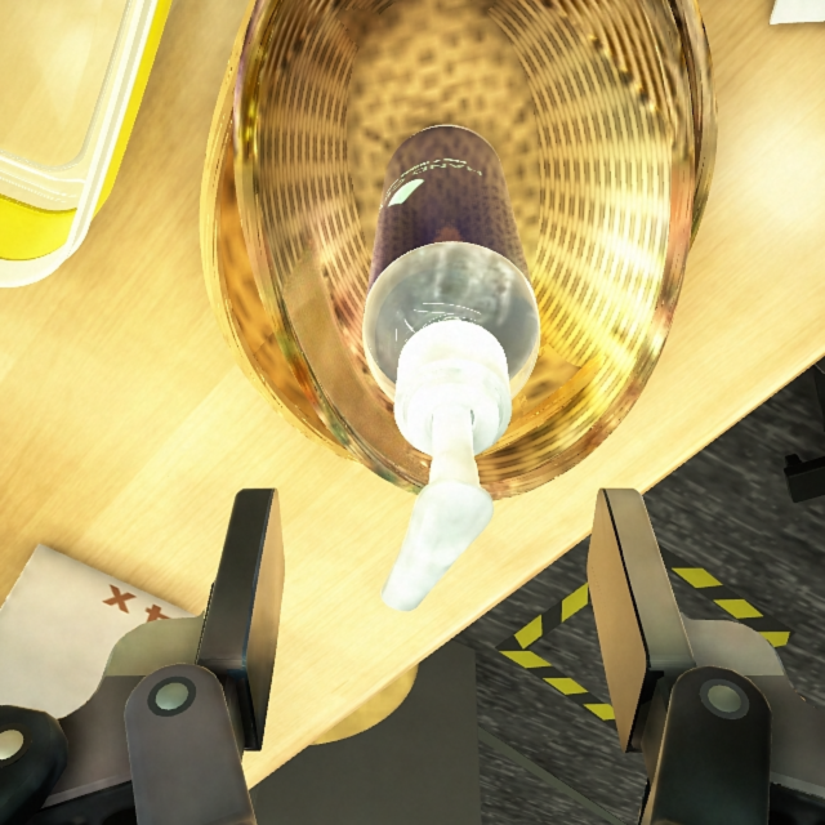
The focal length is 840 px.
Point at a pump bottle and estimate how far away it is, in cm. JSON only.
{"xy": [440, 347], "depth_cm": 18.8}
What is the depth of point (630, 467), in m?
0.43
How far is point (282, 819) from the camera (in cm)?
136.4
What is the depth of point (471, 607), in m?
0.48
